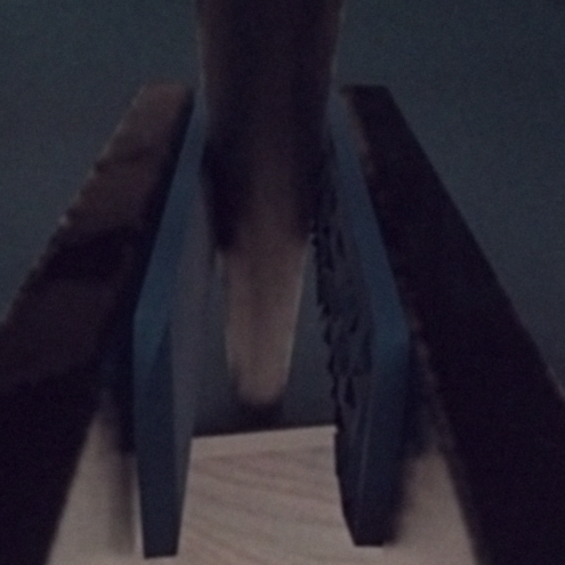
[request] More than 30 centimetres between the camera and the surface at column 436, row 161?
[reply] Nope
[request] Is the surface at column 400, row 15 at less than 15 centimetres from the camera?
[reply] Nope
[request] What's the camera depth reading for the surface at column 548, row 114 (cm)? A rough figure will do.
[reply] Approx. 22 centimetres
